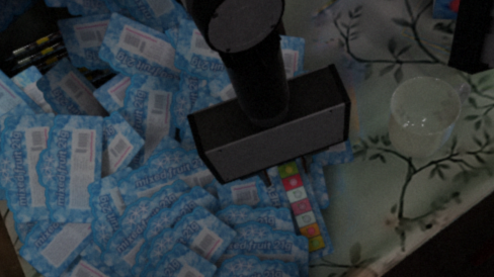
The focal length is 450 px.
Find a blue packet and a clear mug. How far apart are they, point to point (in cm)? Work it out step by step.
Blue packet: at (23, 200), depth ≈ 60.0 cm
Clear mug: at (428, 117), depth ≈ 64.5 cm
Difference in the image plane ≈ 56.6 cm
Depth difference = 64.5 - 60.0 = 4.5 cm
Straight-line distance = √(difference in the image plane² + depth difference²) = √(56.6² + 4.5²) = 56.8 cm
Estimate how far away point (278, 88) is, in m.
0.34
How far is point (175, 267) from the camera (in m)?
0.58
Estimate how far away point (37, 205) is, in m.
0.60
